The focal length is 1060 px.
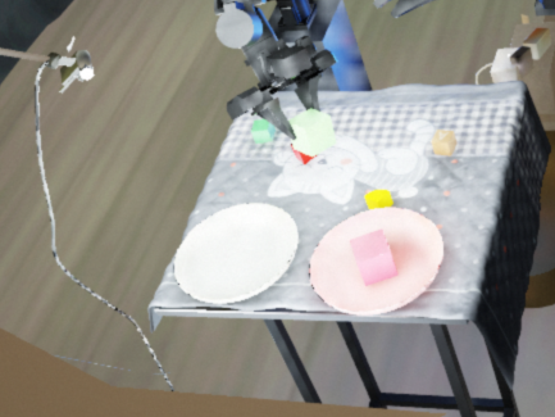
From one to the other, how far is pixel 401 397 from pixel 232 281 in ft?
2.445

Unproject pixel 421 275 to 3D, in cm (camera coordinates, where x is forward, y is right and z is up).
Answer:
(149.6, 20.3, -9.4)

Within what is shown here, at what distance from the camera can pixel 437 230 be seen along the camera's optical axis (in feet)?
4.961

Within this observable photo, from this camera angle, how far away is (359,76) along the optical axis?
85.34 inches

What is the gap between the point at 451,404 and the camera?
2163 millimetres

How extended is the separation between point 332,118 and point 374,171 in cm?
16.8

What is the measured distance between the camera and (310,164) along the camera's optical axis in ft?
5.714

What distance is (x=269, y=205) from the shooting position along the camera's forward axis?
1.666 m

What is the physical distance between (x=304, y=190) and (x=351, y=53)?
20.59 inches

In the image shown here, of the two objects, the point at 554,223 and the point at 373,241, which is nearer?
the point at 373,241

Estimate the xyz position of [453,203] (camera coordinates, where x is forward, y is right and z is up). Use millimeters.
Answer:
(1577, 262, 7)

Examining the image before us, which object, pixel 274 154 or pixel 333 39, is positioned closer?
pixel 274 154

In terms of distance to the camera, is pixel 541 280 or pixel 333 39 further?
pixel 541 280

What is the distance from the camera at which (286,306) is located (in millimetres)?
1536

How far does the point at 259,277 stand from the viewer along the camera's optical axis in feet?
5.231

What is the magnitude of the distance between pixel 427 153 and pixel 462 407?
1.459 ft

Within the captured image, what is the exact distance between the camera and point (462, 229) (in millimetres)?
1534
